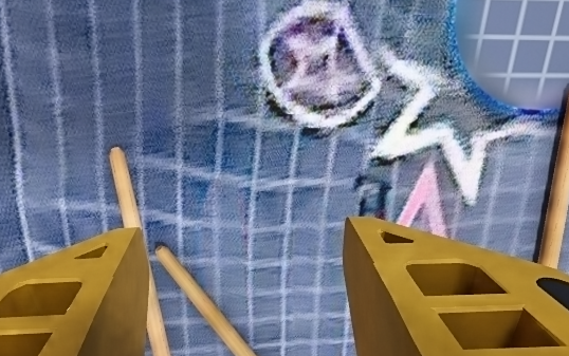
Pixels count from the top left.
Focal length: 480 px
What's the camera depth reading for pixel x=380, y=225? Approx. 90 millimetres
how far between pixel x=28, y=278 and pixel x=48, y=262 Approx. 5 millimetres
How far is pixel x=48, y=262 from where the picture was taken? Approx. 76 millimetres
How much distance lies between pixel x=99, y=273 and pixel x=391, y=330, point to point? Approx. 43 millimetres
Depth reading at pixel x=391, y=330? Approx. 68 millimetres
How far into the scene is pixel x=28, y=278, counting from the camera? Approx. 71 millimetres
